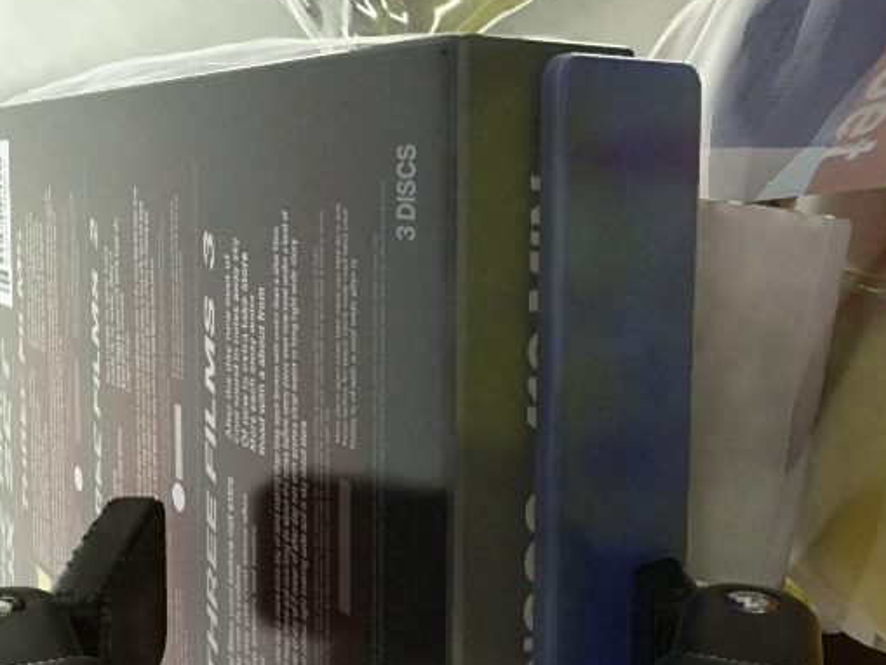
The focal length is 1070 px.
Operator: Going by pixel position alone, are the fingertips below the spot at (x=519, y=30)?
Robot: Yes
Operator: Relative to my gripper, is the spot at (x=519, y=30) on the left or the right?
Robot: Right
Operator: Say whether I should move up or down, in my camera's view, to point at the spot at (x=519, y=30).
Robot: Up
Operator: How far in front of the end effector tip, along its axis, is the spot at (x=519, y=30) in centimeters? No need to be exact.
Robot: 11 centimeters
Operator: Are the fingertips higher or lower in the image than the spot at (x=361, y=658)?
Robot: Higher
